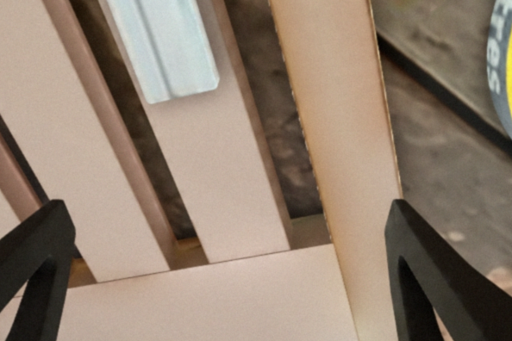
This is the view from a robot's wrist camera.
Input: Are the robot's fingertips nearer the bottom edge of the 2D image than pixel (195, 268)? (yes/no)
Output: no
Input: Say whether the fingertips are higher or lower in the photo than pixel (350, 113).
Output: lower
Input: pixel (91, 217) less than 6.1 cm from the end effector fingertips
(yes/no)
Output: no
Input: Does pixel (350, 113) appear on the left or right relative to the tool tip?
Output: right
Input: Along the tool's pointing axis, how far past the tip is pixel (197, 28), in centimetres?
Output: ~7.8 cm
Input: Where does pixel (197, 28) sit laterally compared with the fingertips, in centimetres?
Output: 1.4 cm left
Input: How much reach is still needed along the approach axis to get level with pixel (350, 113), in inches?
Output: ~3.0 in
